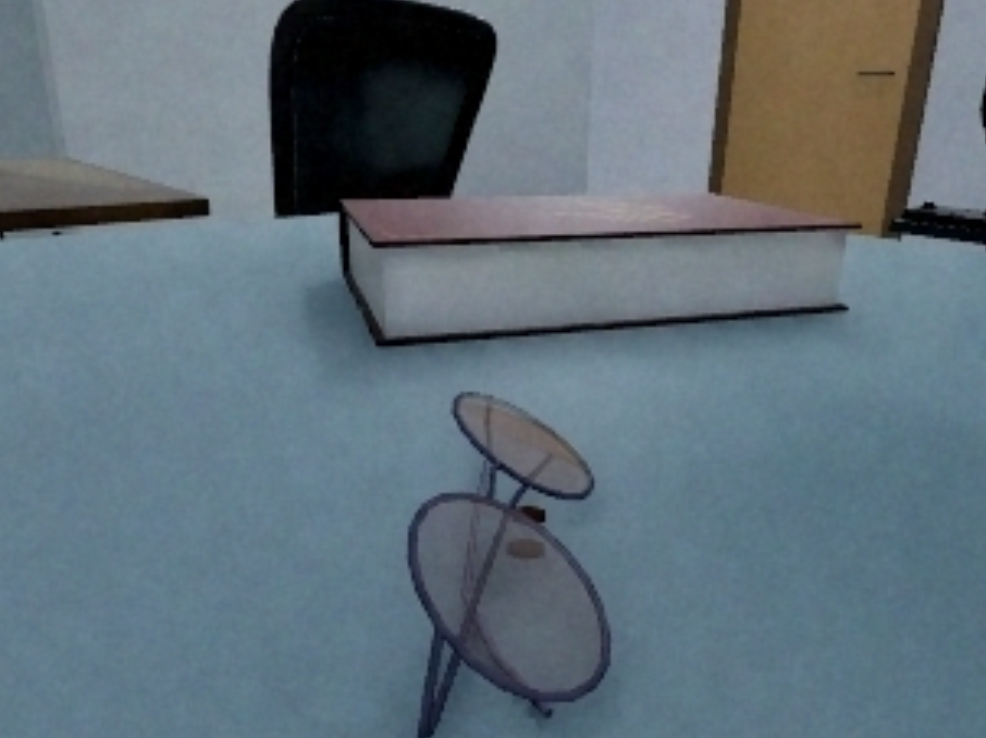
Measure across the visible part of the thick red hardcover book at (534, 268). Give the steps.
True size: about 29.6 cm
Edges: (343, 273), (841, 261)
Size in pixels = sqrt((841 - 343)^2 + (273 - 261)^2) = 498 px
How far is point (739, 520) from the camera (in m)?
0.21
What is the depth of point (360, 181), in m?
1.35
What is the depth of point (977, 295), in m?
0.48
